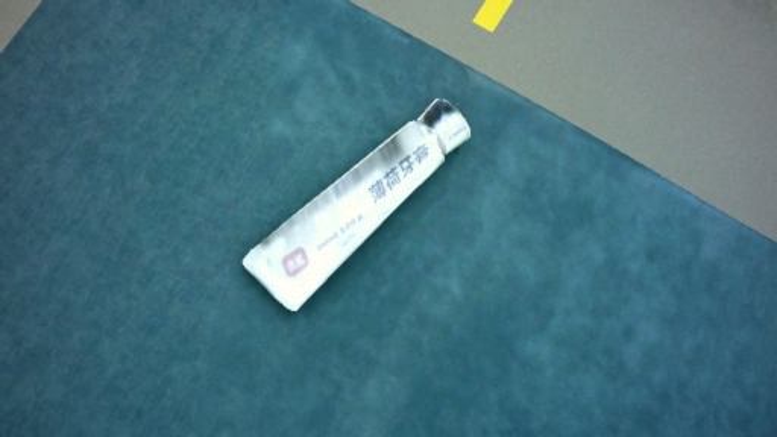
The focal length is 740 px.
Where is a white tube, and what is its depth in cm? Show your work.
Pixel: (381, 173)
Edge pixels: (266, 288), (427, 127)
Apparent span = √((427 − 266)² + (288 − 127)²) = 228 px
True span ≈ 15.4 cm
Distance = focal length × true span / apparent span = 740 × 15.4 / 228 = 50.0 cm
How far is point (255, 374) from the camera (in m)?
0.489
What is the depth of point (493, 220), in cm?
53.2
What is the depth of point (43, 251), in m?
0.497
